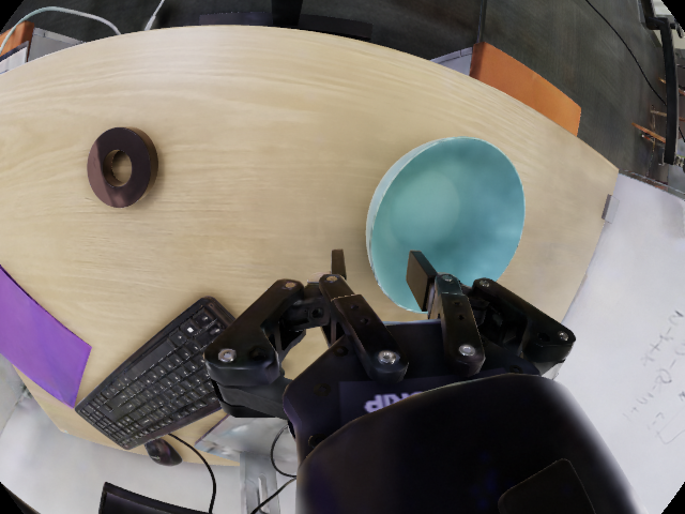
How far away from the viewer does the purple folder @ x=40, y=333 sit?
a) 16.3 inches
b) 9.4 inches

b)

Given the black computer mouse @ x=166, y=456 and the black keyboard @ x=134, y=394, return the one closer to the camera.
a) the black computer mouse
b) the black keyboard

b)

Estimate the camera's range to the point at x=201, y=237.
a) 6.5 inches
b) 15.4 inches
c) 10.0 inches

c)

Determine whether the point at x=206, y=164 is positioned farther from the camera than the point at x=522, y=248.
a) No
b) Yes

a)

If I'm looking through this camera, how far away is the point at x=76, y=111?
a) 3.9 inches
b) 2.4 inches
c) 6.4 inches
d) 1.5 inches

c)

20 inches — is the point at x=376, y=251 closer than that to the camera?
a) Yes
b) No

a)

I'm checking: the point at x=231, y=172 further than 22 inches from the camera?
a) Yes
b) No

b)

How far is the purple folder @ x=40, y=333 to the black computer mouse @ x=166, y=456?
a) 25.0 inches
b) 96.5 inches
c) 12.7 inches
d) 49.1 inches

c)

